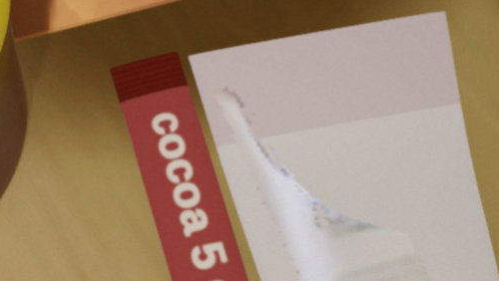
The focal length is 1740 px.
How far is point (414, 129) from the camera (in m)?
0.425
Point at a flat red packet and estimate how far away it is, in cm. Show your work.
Location: (200, 221)
Opposite edges: (156, 229), (226, 209)
Span in pixels = √((226 − 156)² + (229 − 209)²) = 73 px
Actual span ≈ 1.7 cm
Depth = focal length × actual span ÷ span in pixels = 1740 × 1.7 ÷ 73 = 40.5 cm
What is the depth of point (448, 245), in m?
0.398
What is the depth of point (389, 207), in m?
0.408
